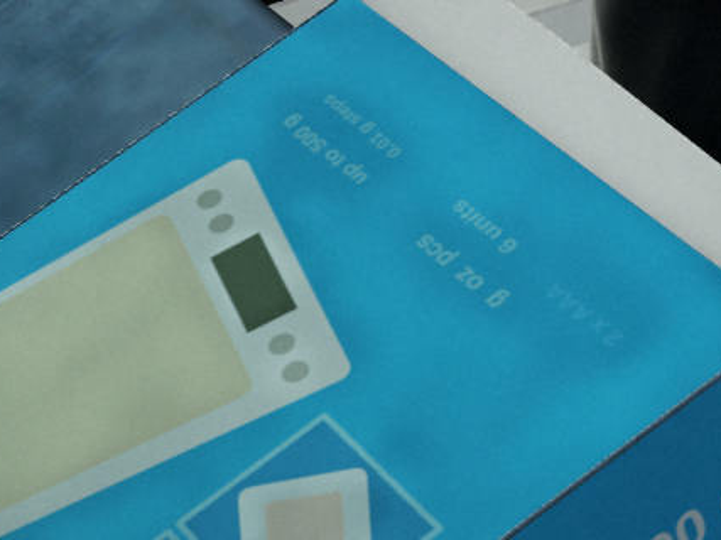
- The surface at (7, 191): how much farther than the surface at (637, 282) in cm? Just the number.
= 15.6
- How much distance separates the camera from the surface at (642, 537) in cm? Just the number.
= 42.6
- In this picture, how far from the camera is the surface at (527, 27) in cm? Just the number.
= 46.0
